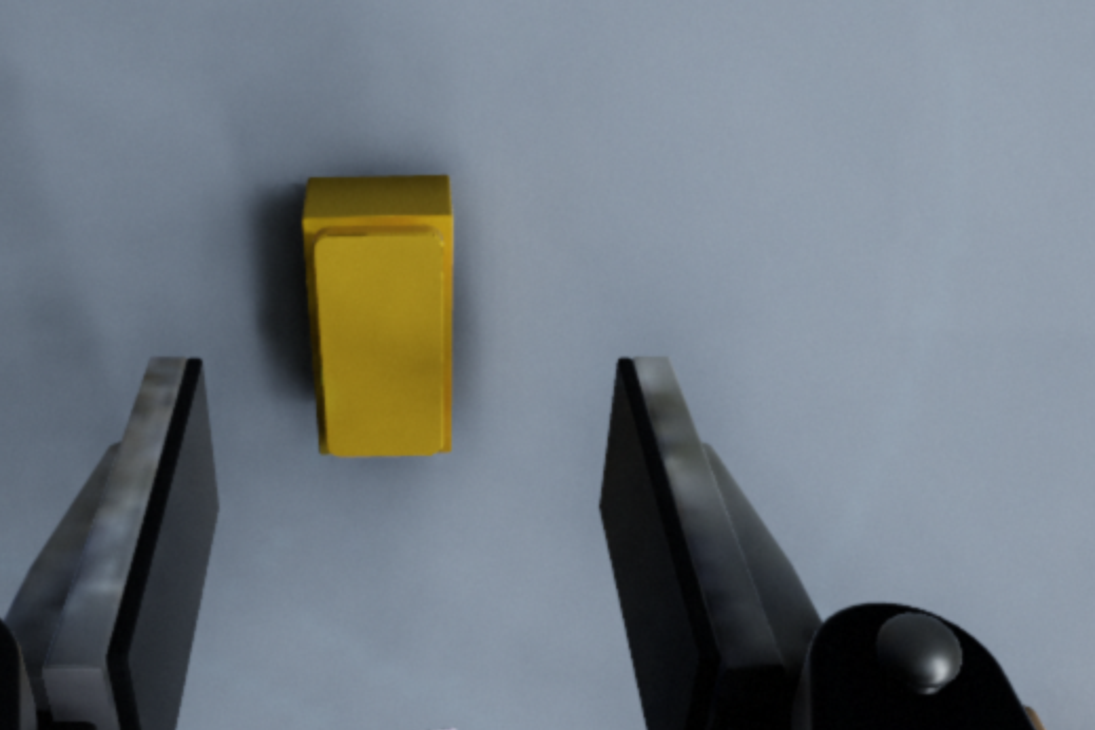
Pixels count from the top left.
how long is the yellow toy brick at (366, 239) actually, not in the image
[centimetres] 3.3 centimeters
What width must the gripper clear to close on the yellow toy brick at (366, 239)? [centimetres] 1.5 centimeters
